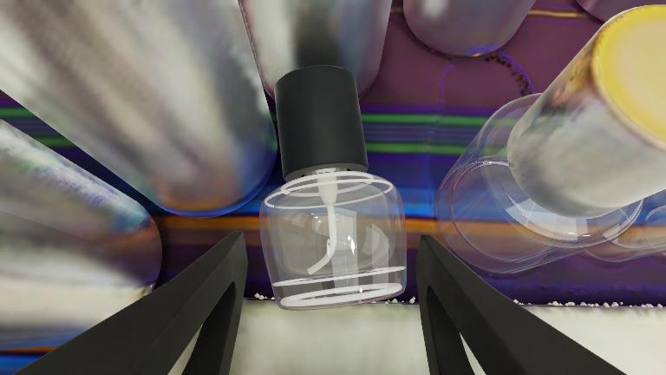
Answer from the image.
depth to the spot at (252, 22) (cm): 12.0
the black cylinder seen at (316, 132) camera depth (cm): 11.3
the clear glass perfume bottle seen at (357, 256)–the black cylinder seen at (316, 132) distance (cm): 3.8
straight-line distance the spot at (660, 100) to the spot at (46, 319) (cm): 13.7
the clear glass perfume bottle seen at (357, 256) compared to the spot at (322, 345), nearer: clear glass perfume bottle seen at (357, 256)
